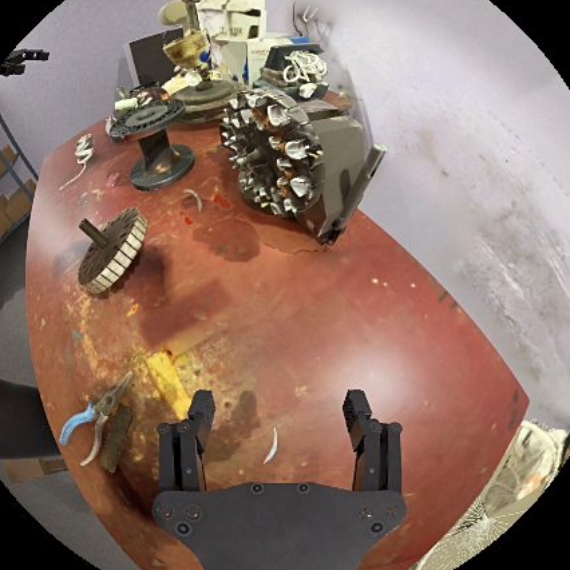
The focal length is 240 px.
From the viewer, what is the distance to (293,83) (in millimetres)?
477

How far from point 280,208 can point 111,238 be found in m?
0.224

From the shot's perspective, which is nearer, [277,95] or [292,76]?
[277,95]

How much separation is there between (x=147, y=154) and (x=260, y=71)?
498mm

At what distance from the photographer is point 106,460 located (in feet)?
0.560

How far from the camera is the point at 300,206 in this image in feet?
0.652

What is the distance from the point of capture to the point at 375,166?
183 mm

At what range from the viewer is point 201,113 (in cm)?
40.5

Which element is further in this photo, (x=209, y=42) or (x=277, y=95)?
(x=209, y=42)

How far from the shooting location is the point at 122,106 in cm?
37.0

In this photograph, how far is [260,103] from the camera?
0.140 metres

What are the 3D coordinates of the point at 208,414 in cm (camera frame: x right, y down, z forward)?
(-3.8, 6.6, 10.4)

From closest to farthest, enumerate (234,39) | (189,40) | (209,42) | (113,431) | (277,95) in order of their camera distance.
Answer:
(277,95)
(113,431)
(189,40)
(209,42)
(234,39)

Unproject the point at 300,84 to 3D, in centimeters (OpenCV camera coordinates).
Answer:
(4.8, -54.3, 48.6)

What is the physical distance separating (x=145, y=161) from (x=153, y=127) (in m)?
0.106

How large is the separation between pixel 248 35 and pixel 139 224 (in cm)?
61.8

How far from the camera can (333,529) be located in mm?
48
